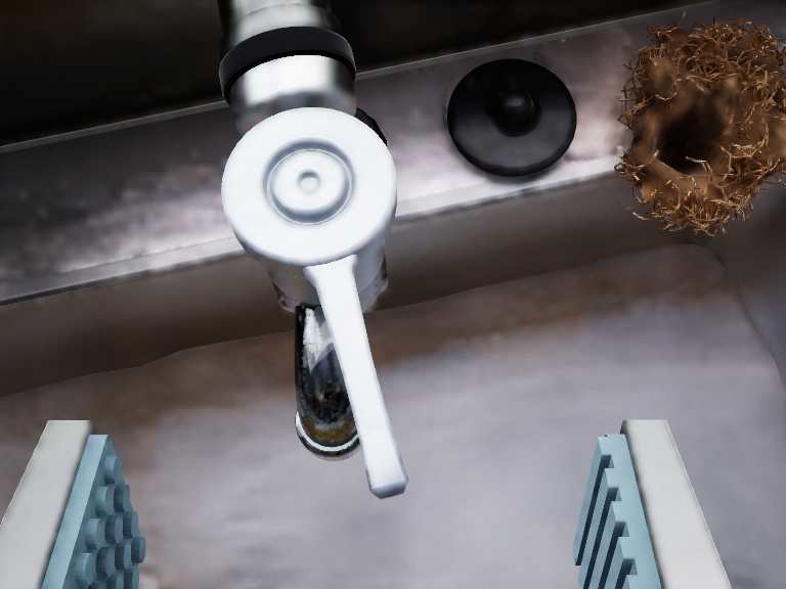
Find: distance between gripper tips and the white tap lever.

I'd put it at 0.053 meters.

Report the distance the brown scourer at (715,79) lies ahead of the fingertips along the gripper's heading.

0.223 meters forward.

How far past the fingertips, in the pointing direction, is the black sink stopper?

Still 0.220 meters.

How much does the wrist need to advance for the fingertips to be even with pixel (393,66)?

0.253 meters along the approach axis.

How far forward of the tool tip is pixel (26,146), along the tool axis?

Something like 0.226 meters.

